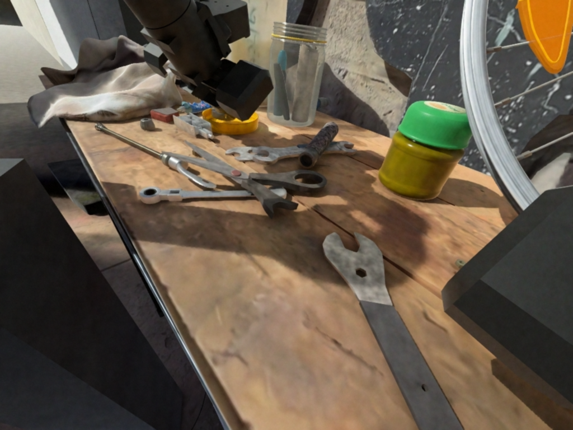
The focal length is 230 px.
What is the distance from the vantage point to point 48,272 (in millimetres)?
275

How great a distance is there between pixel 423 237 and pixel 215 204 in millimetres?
202

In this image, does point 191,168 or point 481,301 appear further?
point 191,168

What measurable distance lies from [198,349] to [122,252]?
58.98 inches

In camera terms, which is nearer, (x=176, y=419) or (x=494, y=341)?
(x=494, y=341)

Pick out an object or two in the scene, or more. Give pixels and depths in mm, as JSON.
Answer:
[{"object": "small jar", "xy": [410, 180], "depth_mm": 253}, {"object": "silver bicycle wheel", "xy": [545, 17], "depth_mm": 172}, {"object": "mottled dark cylinder", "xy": [326, 135], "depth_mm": 315}, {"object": "clear open jar", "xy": [304, 58], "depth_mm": 344}, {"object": "scissors", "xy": [271, 198], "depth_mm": 211}, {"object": "dark handled cone wrench", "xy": [435, 416], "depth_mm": 109}]

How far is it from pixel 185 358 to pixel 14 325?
34.62 inches

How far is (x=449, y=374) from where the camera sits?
0.128 meters

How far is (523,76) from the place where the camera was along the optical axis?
1.062 ft

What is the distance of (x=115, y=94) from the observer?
0.362 metres

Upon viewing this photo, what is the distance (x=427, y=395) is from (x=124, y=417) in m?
0.611

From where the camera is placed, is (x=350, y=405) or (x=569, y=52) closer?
(x=350, y=405)

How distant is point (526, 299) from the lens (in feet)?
0.208

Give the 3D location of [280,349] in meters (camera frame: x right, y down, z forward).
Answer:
(-0.003, 0.076, 0.129)

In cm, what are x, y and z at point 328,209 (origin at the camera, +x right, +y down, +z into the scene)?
(4.3, -0.6, 23.5)

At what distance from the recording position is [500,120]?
35.6 cm

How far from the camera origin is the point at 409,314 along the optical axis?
6.05 inches

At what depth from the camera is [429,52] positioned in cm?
38.9
